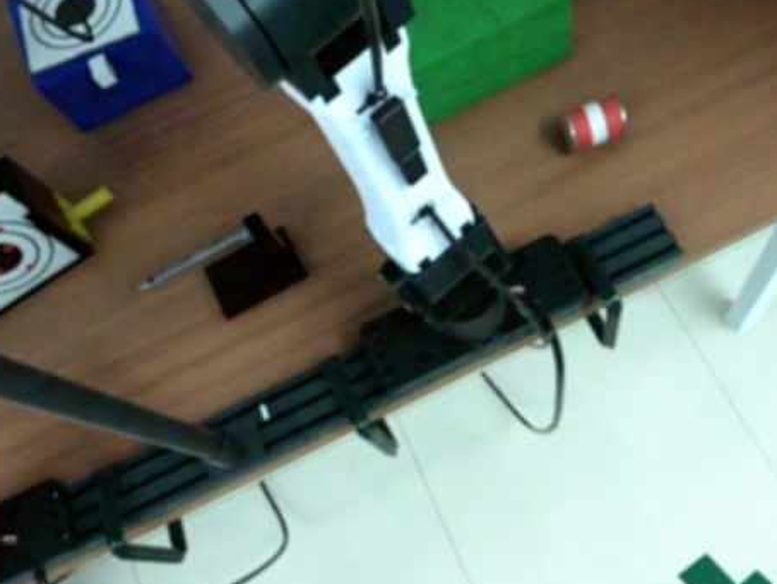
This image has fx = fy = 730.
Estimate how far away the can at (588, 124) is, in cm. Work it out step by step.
Physical size: about 6.1 cm
Endpoints: (564, 133), (624, 113)
Apparent size = sqrt((624 - 564)^2 + (133 - 113)^2) = 63 px
Depth = focal length * physical size / apparent size = 730 * 6.1 / 63 = 70.7 cm
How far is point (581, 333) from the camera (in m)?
1.499
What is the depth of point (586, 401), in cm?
145.1
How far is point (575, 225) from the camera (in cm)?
71.9
